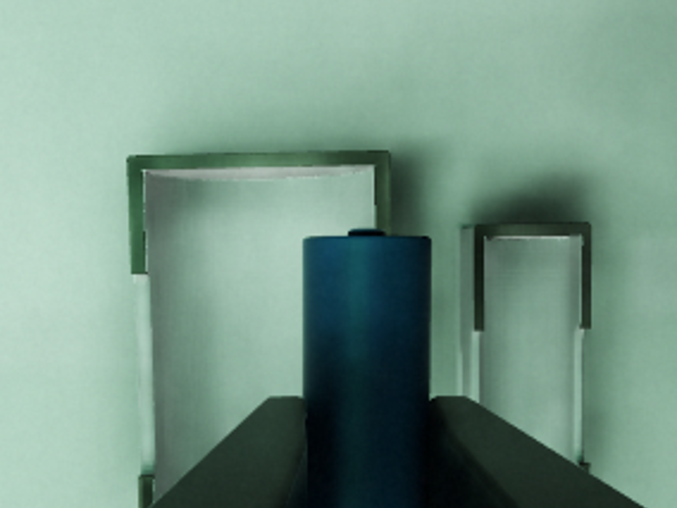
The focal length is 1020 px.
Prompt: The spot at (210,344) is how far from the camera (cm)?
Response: The camera is 16.9cm from the spot at (210,344).

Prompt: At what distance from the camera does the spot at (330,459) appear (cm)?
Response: It's about 10.5cm away.

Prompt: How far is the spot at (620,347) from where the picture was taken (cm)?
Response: It's 17.6cm away.

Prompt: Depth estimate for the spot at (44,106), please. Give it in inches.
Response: About 6.7in.

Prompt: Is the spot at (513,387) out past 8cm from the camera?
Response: yes

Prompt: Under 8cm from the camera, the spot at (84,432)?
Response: no

